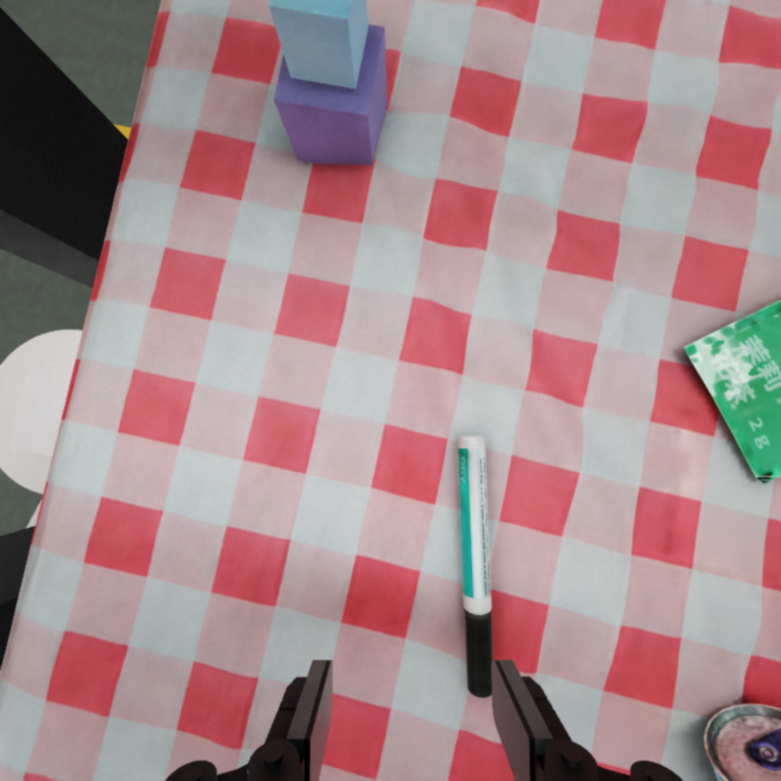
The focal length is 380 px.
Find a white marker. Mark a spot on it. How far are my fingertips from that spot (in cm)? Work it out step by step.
Where the fingertips would meet: at (412, 689), depth ≈ 13.8 cm
White marker: at (480, 544), depth ≈ 21.8 cm
Ahead = object depth − fingertip depth = 21.8 − 13.8 = 8.0 cm
Right of the fingertips ≈ 4.3 cm
Down from the fingertips ≈ -2.0 cm
Straight-line distance = √(ahead² + right² + down²) = √(8.0² + 4.3² + (-2.0)²) = 9.3 cm
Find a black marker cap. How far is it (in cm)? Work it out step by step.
Pixel: (475, 635)
Opposite edges: (477, 615), (480, 697)
Size in pixels = √((480 − 477)² + (697 − 615)²) = 82 px
True size ≈ 4.4 cm
Depth = focal length × true size ÷ size in pixels = 380 × 4.4 ÷ 82 = 20.4 cm
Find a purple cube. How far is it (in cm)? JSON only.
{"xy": [360, 111], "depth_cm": 20.1}
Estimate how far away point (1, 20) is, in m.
0.290
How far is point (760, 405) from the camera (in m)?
0.229
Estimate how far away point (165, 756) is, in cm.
22.7
